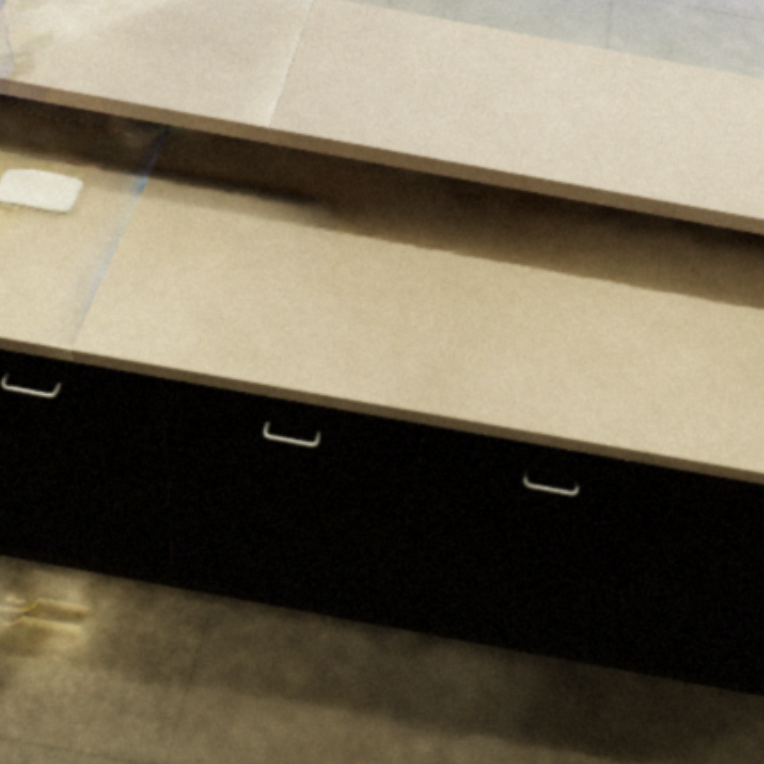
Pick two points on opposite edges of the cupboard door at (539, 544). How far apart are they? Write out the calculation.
Physical size ≈ 47.8 cm
Endpoints: (407, 520), (642, 563)
Size in pixels = √((642 − 407)² + (563 − 520)²) = 239 px
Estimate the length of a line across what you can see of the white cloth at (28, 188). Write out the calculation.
Physical size ≈ 15.3 cm
Endpoints: (0, 183), (78, 199)
Size in pixels = √((78 − 0)² + (199 − 183)²) = 80 px
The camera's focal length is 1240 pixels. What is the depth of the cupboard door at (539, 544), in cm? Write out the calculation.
Distance = focal length × physical size ÷ size in pixels = 1240 × 47.8 ÷ 239 = 248.0 cm
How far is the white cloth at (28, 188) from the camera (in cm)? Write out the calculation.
Distance = focal length × physical size ÷ size in pixels = 1240 × 15.3 ÷ 80 = 237.2 cm
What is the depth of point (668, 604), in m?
2.583
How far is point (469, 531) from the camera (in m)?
2.477
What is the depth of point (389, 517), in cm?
247.6
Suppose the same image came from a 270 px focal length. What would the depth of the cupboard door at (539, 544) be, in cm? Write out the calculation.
Distance = focal length × physical size ÷ size in pixels = 270 × 47.8 ÷ 239 = 54.0 cm
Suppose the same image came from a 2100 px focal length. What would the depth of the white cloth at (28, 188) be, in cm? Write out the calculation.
Distance = focal length × physical size ÷ size in pixels = 2100 × 15.3 ÷ 80 = 401.6 cm
